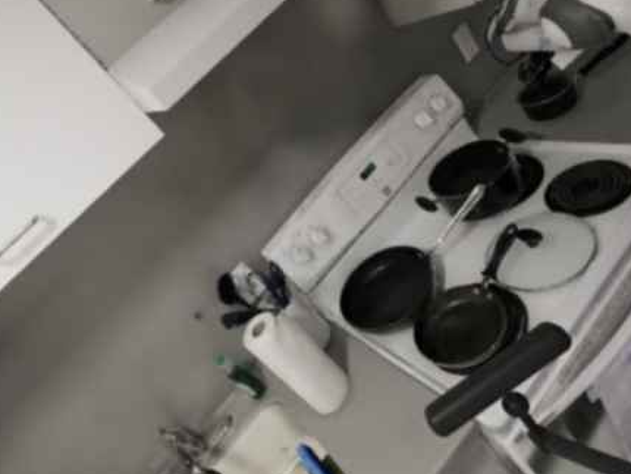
- What's the as-the-crow-flies distance from the small glass lid at (x=548, y=87) to the point at (x=41, y=231)? Use centimetres. Digits only.
= 134.5
- From the camera, how far is the black cooking pot at (x=443, y=178)? Use centimetres. Digits only.
= 141.4
- Depth-wise, which is further back, the green dish soap bottle at (x=250, y=389) or the small black frying pan at (x=457, y=332)?
= green dish soap bottle
- Report the depth value at the white paper towel roll at (x=326, y=395). Use centimetres. Digits only.
= 112.4
- From the camera's point of view, is the point at (x=49, y=319) or the small glass lid at (x=548, y=87) farther away?
= small glass lid at (x=548, y=87)
- Of the two, the point at (x=41, y=231) and the large black frying pan at (x=398, y=303), which one is farther back?
= large black frying pan at (x=398, y=303)
- Could you tell me how far apart the black cooking pot at (x=443, y=178) and the large black frying pan at (x=398, y=303) really are? Use centimetres. Digits only.
= 40.9
- Find the depth of the point at (x=539, y=118). Use centimetres. Digits only.
= 141.2
